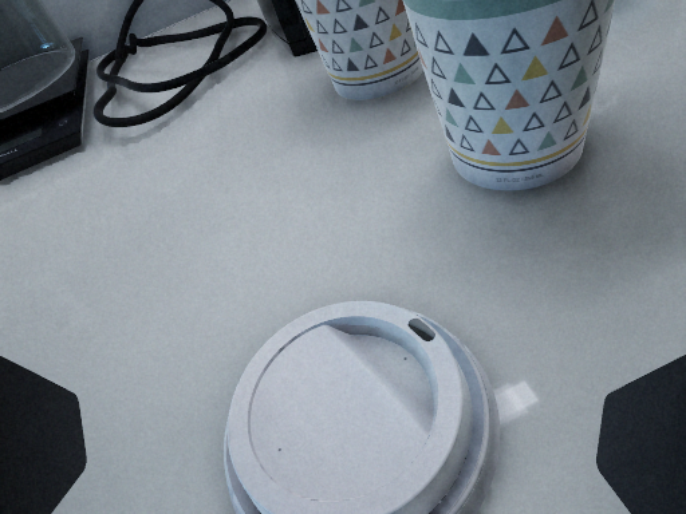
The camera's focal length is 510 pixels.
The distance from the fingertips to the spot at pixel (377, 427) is 83 millimeters.
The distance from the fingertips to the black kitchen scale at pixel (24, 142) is 402 millimeters.
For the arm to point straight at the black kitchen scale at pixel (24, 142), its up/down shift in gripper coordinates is 32 millimeters up.
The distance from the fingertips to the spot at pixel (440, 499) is 85 millimeters.
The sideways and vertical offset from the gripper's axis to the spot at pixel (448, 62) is 38 millimeters right and 65 millimeters up.
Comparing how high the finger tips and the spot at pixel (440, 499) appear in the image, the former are higher.
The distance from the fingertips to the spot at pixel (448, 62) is 152 millimeters.
